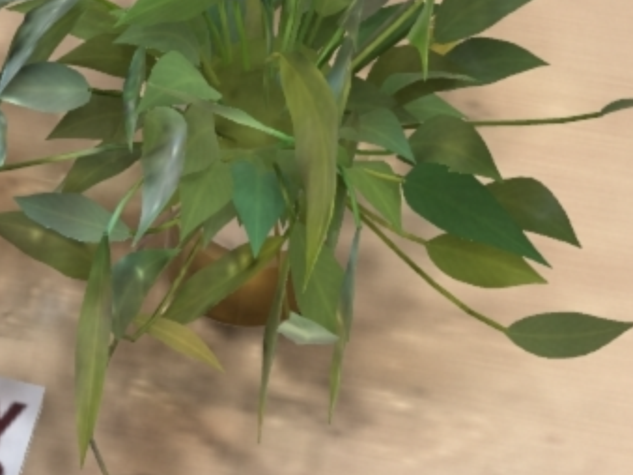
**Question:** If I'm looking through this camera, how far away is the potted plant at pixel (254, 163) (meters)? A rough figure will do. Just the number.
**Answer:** 2.8

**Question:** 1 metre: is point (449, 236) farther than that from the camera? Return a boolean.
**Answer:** True

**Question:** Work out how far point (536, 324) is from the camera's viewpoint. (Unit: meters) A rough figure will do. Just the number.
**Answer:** 2.7

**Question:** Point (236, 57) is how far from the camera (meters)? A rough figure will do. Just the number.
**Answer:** 2.8

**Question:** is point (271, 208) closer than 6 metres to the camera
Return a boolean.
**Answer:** True

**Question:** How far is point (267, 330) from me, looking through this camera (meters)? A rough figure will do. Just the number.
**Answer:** 2.7

